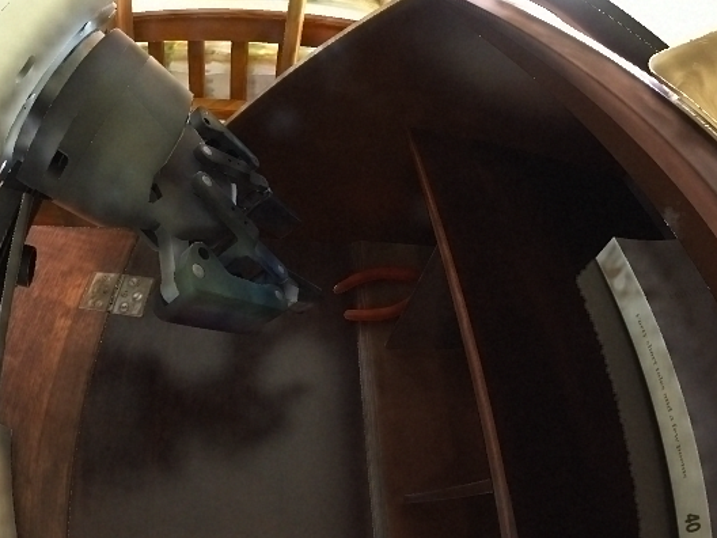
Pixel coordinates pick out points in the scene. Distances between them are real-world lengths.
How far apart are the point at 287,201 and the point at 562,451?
0.913ft

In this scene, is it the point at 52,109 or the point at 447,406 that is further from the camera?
the point at 447,406

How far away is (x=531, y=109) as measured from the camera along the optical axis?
23.8 centimetres

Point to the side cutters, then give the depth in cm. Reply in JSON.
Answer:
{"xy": [413, 273], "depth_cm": 32.3}

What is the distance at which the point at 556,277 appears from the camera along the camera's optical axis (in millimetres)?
178

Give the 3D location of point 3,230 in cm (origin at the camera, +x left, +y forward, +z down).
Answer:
(14.9, 9.1, -1.3)

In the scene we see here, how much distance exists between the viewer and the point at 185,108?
0.117 m

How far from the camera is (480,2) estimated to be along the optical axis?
115mm

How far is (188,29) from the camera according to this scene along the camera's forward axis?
536 millimetres

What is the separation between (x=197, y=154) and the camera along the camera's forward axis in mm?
153

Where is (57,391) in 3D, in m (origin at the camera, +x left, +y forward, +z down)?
(0.243, 0.197, 0.104)

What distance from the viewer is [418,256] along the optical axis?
35.2 centimetres

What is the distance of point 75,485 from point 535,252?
1.160 feet

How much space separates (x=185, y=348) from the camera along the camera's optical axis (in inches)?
9.89

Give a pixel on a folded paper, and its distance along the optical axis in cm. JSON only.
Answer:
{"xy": [706, 76], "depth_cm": 4.9}

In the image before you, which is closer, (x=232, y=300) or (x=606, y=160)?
(x=232, y=300)

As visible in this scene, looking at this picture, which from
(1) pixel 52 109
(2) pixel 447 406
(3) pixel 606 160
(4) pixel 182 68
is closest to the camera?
(1) pixel 52 109

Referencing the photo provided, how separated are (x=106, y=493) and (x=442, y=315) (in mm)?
279

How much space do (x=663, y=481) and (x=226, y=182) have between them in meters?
0.281
